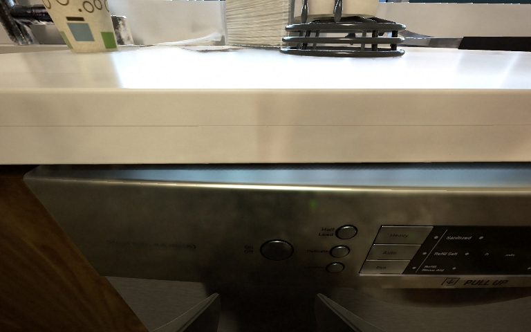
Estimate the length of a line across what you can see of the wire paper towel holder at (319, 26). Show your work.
True size ≈ 14.0 cm
Edge pixels: (285, 27), (404, 30)
Size in pixels = √((404 - 285)² + (30 - 27)²) = 119 px
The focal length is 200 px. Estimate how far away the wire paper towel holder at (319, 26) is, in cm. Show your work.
Depth = focal length · true size / size in pixels = 200 · 14.0 / 119 = 23.5 cm
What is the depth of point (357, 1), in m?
0.217
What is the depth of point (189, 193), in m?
0.106
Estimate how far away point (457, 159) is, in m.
0.106
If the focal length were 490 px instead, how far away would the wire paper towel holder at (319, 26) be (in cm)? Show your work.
Depth = focal length · true size / size in pixels = 490 · 14.0 / 119 = 57.6 cm
